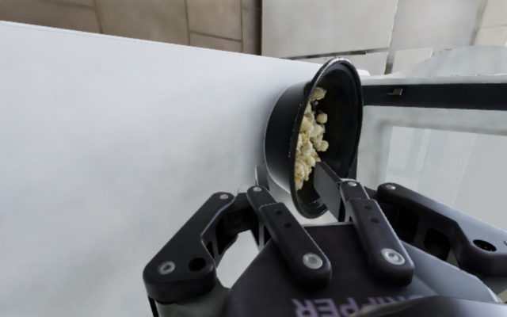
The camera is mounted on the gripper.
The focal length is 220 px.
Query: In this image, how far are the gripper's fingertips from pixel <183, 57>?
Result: Approx. 12 cm.
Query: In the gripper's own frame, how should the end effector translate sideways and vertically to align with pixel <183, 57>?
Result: Left: 8 cm / up: 8 cm.
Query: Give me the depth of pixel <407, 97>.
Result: Approx. 30 cm.
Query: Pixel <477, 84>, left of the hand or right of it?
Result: Right.
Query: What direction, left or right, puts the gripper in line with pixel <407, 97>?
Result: Right.
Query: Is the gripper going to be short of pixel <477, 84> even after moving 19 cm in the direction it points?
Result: No.
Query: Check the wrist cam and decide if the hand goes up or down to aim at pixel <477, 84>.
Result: Up.
